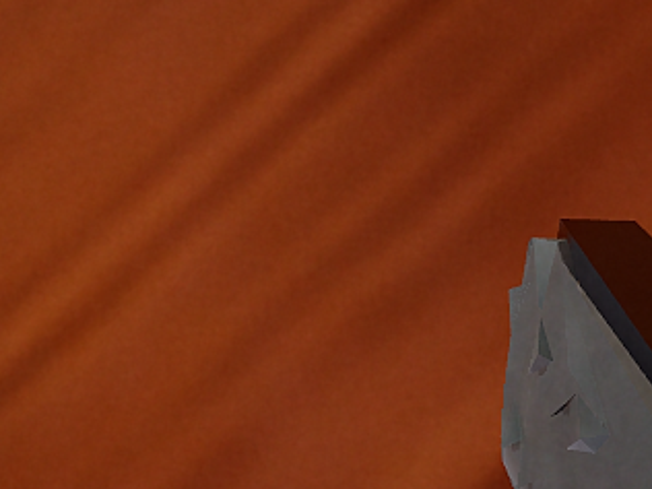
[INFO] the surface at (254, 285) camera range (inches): 5.6
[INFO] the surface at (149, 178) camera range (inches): 5.5
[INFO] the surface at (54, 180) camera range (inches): 5.4
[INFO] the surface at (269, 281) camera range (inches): 5.6
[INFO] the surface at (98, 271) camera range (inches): 5.4
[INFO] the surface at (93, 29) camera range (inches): 5.5
